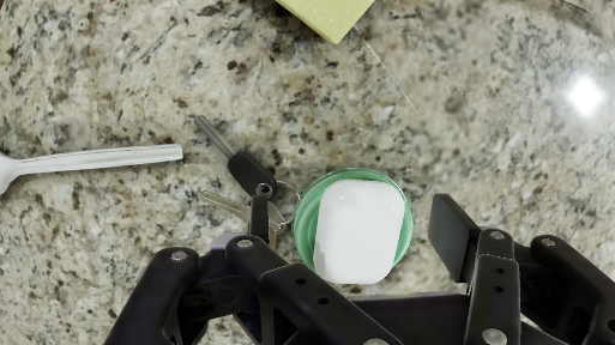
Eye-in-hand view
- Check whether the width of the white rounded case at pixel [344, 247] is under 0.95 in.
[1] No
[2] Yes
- [1] No
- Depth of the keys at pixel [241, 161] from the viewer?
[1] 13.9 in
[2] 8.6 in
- [2] 8.6 in
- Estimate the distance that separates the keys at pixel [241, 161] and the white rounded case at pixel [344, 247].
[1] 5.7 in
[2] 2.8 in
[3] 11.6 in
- [2] 2.8 in
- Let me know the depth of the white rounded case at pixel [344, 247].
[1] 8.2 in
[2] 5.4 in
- [1] 8.2 in
